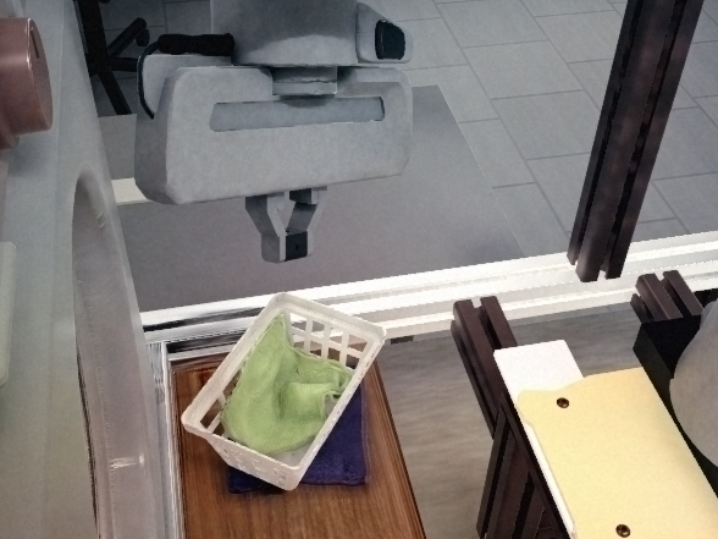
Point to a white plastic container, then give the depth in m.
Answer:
(296,462), 0.687 m

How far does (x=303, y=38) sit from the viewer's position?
19.78 inches

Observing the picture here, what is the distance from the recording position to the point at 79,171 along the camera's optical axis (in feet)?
1.367

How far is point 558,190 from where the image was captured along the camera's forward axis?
235.3cm

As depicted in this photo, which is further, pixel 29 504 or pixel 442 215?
pixel 442 215

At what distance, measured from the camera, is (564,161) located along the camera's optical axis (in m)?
2.443

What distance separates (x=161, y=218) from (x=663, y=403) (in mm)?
688

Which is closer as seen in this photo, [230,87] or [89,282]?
[230,87]

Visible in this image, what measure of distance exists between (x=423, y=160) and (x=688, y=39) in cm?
58.5

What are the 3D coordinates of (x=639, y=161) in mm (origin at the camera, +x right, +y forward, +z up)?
(225, 715, 86)

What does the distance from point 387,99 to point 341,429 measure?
10.77 inches

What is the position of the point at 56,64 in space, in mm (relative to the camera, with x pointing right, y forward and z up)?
(-136, 403, 92)

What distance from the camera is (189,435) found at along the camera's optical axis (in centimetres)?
71.8

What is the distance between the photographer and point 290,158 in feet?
1.765

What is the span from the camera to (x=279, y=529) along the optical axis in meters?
0.659

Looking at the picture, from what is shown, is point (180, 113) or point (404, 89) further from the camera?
point (404, 89)

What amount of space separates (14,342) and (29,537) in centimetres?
6.8

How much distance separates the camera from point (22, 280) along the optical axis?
30.0 cm
